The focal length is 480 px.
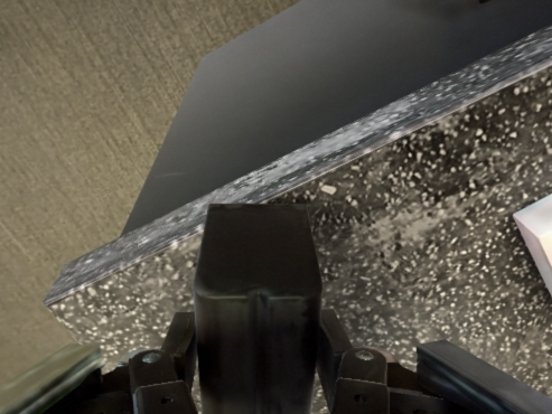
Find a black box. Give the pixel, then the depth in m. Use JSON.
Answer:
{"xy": [236, 274], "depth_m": 0.145}

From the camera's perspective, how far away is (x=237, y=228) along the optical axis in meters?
0.170

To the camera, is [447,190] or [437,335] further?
[437,335]

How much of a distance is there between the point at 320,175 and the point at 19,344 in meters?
1.381

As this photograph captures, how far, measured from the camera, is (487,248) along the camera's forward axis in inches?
8.64

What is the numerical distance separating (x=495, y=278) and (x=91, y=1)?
0.959 meters

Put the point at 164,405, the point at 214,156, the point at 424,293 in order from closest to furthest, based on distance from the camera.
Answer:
the point at 164,405, the point at 424,293, the point at 214,156

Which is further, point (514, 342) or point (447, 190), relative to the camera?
point (514, 342)

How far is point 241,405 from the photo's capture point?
15.6 centimetres

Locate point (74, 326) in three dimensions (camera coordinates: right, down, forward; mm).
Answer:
(-97, 57, 225)

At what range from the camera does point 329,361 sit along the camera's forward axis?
14.5 centimetres

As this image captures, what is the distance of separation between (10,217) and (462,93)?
1178mm

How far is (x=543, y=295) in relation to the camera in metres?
0.233

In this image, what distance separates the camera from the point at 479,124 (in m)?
0.194

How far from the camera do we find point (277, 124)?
32.9cm

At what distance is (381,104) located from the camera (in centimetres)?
26.9

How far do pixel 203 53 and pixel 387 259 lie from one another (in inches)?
34.49

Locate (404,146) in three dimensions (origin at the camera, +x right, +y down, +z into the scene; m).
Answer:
(0.051, -0.024, 0.196)
